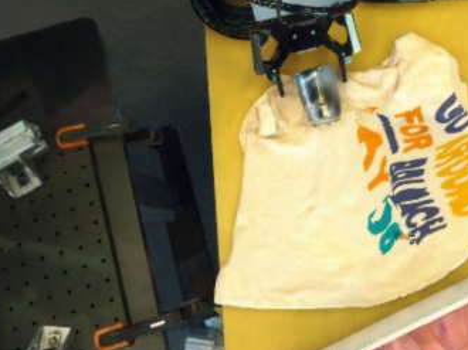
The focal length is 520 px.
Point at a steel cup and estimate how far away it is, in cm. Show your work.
Position in the image: (325, 92)
Edges: (313, 68), (324, 125)
Span in the image = sqrt((324 - 313)^2 + (125 - 68)^2) = 58 px
Actual span ≈ 8.5 cm
Distance from the camera = focal length * actual span / span in the image = 520 * 8.5 / 58 = 76.2 cm
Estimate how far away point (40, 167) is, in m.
0.698
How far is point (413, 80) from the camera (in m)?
0.739
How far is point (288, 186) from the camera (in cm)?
75.0
